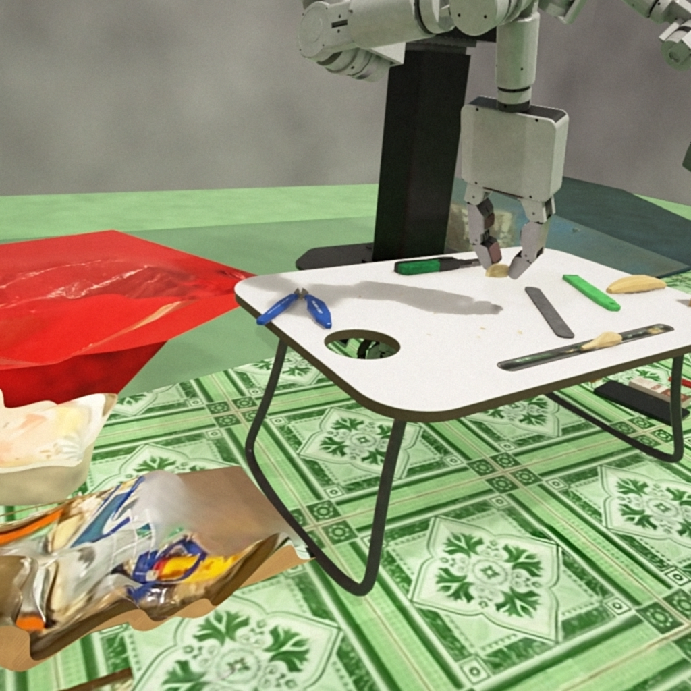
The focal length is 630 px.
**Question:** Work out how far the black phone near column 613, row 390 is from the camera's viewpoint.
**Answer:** Approximately 167.1 centimeters

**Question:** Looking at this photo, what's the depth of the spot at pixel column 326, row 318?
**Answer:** Approximately 100.2 centimeters

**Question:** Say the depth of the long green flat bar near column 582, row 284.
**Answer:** Approximately 127.4 centimeters

